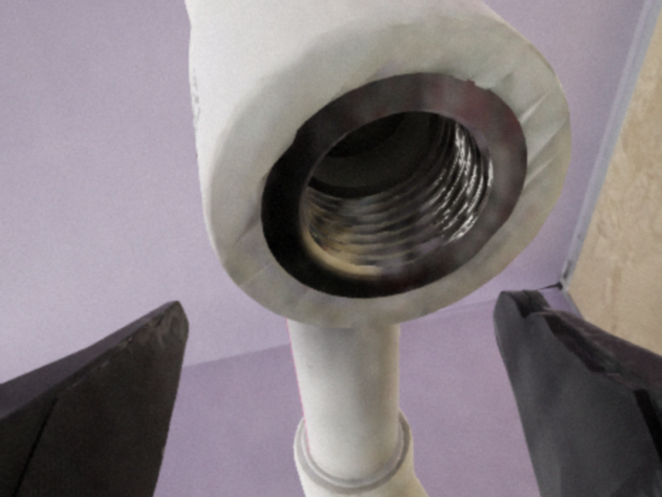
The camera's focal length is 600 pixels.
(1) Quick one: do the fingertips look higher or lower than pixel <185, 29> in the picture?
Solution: Lower
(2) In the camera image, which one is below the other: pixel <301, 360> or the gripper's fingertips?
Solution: Pixel <301, 360>
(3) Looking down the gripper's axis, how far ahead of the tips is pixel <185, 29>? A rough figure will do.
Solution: Roughly 39 cm
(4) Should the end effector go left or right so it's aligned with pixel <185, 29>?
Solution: Left
